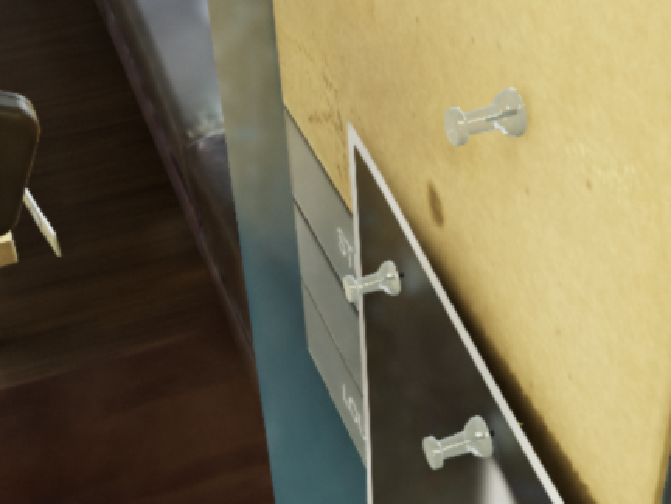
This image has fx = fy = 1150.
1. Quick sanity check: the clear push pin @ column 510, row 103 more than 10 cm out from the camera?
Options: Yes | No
Yes
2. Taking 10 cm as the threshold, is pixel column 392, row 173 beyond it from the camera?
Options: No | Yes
Yes
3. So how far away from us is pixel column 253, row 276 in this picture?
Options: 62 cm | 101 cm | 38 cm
62 cm
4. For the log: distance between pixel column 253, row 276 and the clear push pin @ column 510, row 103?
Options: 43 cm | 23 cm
43 cm
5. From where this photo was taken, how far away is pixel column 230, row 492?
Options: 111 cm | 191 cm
191 cm
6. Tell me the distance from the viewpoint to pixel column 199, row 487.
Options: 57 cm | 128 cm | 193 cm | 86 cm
193 cm
